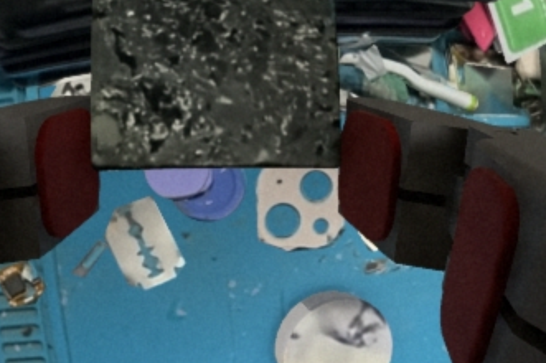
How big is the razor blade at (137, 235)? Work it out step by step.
True size ~ 3.3 cm
Edges: (122, 206), (161, 283)
Size in the image = sqrt((161 - 122)**2 + (283 - 206)**2) = 86 px
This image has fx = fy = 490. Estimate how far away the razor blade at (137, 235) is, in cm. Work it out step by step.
Depth = focal length * true size / size in the image = 490 * 3.3 / 86 = 18.8 cm
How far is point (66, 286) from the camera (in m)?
0.188
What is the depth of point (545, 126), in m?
0.191
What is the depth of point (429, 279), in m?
0.199
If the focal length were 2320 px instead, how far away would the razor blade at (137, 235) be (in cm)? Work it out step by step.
Depth = focal length * true size / size in the image = 2320 * 3.3 / 86 = 89.0 cm
